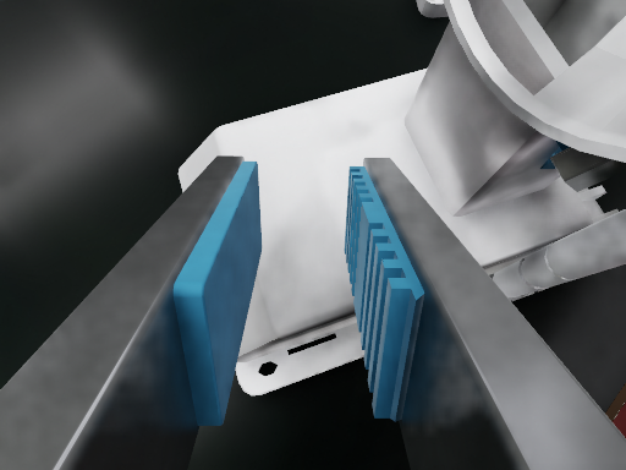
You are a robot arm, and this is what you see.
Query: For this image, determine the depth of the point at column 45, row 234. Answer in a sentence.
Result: The range from the camera to the point at column 45, row 234 is 6.0in.
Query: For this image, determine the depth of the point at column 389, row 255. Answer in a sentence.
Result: The range from the camera to the point at column 389, row 255 is 1.8in.
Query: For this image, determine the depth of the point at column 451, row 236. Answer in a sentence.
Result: The range from the camera to the point at column 451, row 236 is 1.8in.
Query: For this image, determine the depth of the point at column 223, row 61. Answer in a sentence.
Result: The range from the camera to the point at column 223, row 61 is 7.1in.
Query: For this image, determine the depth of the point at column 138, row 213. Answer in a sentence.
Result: The range from the camera to the point at column 138, row 213 is 6.1in.
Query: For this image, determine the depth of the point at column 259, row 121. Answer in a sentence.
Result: The range from the camera to the point at column 259, row 121 is 4.8in.
